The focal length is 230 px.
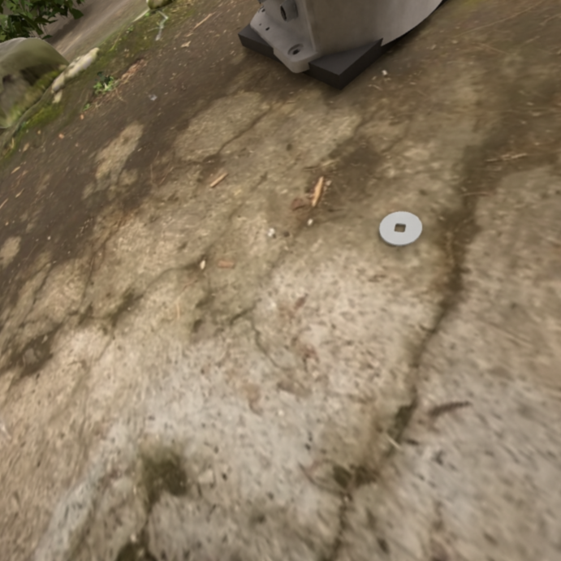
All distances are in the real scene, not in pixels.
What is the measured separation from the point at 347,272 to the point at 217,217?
5.05 inches

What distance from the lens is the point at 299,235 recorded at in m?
0.175

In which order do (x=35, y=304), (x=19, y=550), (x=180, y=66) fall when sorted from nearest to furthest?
(x=19, y=550) < (x=35, y=304) < (x=180, y=66)

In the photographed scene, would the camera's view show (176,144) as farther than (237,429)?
Yes

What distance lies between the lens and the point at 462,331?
0.395 feet

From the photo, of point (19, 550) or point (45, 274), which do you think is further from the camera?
point (45, 274)

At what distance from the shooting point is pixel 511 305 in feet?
0.383

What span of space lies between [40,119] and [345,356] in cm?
73.0

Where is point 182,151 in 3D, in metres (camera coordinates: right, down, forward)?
(-0.116, -0.153, 0.271)

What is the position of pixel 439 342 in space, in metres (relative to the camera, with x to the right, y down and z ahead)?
(0.084, 0.032, 0.123)

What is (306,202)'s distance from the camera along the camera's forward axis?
0.183 meters

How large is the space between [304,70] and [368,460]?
1.049ft

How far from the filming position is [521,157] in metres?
0.138

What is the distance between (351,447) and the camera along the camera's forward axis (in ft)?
0.398

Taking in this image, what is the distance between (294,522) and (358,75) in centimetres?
33.2

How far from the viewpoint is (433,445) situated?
0.363 feet

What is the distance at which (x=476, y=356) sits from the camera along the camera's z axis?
0.378ft
